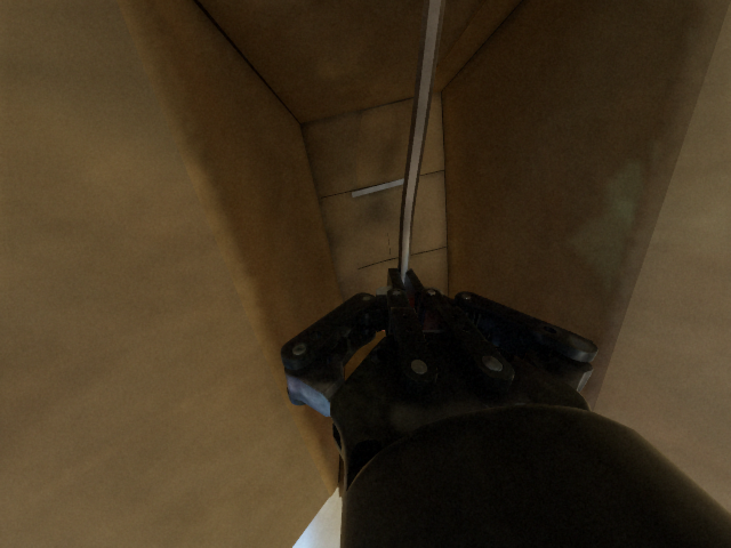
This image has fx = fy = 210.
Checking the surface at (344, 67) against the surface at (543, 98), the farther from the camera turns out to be the surface at (344, 67).
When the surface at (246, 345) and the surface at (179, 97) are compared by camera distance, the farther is the surface at (246, 345).
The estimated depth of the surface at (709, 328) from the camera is 10.4 cm.
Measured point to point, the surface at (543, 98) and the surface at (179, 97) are 21.4 cm apart.
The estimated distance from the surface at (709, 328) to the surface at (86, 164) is 26.6 cm.
